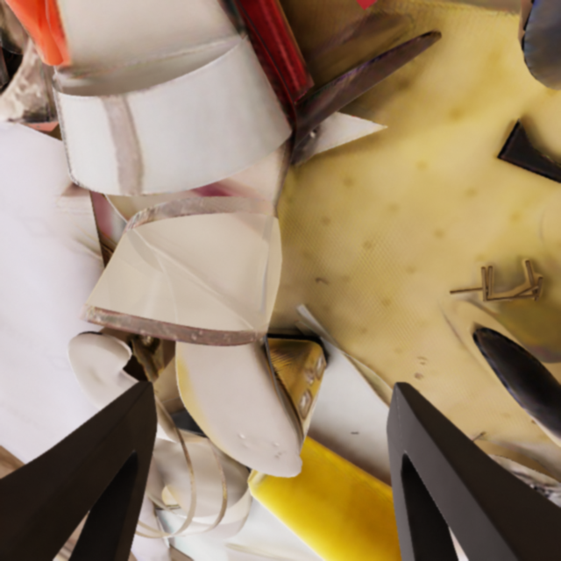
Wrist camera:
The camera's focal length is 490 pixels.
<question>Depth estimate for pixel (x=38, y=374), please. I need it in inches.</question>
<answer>That's 15.1 in.</answer>
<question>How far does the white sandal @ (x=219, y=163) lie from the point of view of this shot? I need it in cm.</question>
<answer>Roughly 16.7 cm.</answer>
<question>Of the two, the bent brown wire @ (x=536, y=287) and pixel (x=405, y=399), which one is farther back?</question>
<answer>The bent brown wire @ (x=536, y=287) is deeper.</answer>
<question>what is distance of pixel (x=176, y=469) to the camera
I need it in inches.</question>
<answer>Approximately 16.6 in.</answer>
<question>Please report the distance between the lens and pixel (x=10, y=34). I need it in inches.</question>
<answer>It's about 9.3 in away.</answer>
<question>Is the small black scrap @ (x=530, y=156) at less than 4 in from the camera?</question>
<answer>no</answer>
